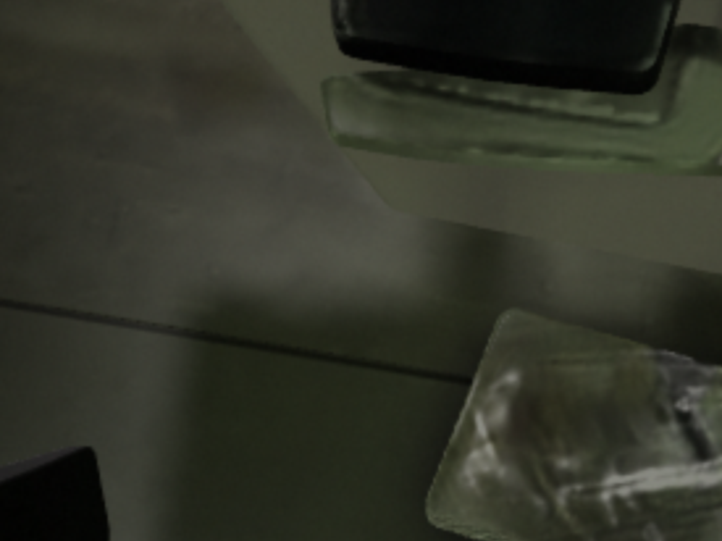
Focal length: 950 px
Looking through the camera, the small clear case at [631, 492] is about 19.8 cm away.
In this image, pixel [195, 132] is behind the black rectangular block at [618, 90] by roughly 14.6 cm.
Between pixel [487, 489] and pixel [568, 256], the one that comes first in depth is pixel [487, 489].
Pixel [594, 153] is at a depth of 12.4 cm.
The picture puts pixel [124, 295] at a depth of 24.6 cm.
Looking through the camera, pixel [655, 195] is about 21.2 cm away.
Straight-line distance, the small clear case at [631, 492] to the black rectangular block at [618, 90]: 10.7 cm.
